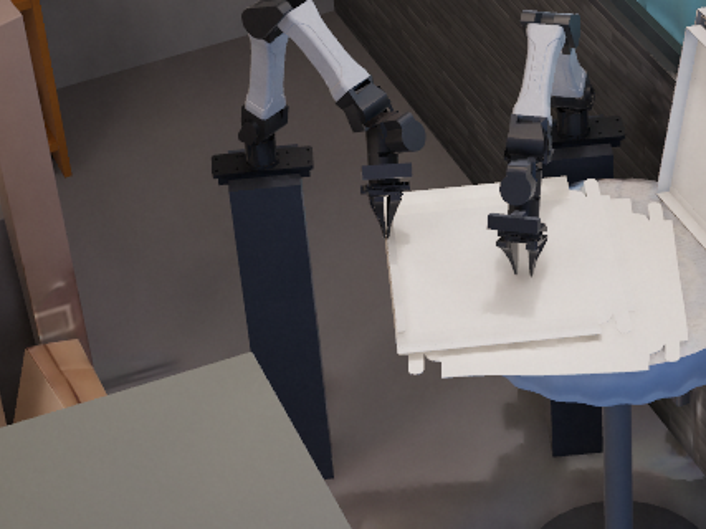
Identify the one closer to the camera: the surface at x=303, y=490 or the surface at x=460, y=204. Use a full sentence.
In the comparison between the surface at x=303, y=490 and the surface at x=460, y=204, the closer to the camera is the surface at x=303, y=490.
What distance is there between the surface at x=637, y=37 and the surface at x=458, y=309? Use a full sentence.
The distance from the surface at x=637, y=37 to the surface at x=458, y=309 is 80 cm.
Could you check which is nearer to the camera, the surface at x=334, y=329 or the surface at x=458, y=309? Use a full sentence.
For the surface at x=334, y=329 versus the surface at x=458, y=309, closer to the camera is the surface at x=458, y=309.
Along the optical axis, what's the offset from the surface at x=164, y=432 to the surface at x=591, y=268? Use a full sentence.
Behind the surface at x=164, y=432, at a greater camera distance, sits the surface at x=591, y=268, by 98 cm.
